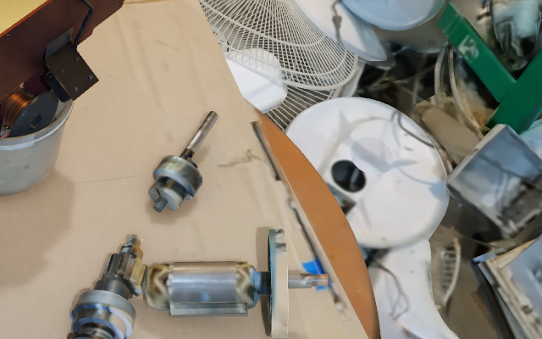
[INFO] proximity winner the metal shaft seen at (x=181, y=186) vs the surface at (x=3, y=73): surface at (x=3, y=73)
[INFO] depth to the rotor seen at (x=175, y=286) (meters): 0.87
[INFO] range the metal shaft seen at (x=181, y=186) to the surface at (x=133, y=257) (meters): 0.08
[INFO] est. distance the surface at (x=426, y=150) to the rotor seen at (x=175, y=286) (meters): 0.99
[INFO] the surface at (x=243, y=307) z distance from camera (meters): 0.87
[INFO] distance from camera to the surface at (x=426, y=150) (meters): 1.80
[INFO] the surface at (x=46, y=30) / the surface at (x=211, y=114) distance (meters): 0.23
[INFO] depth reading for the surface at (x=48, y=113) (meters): 0.91
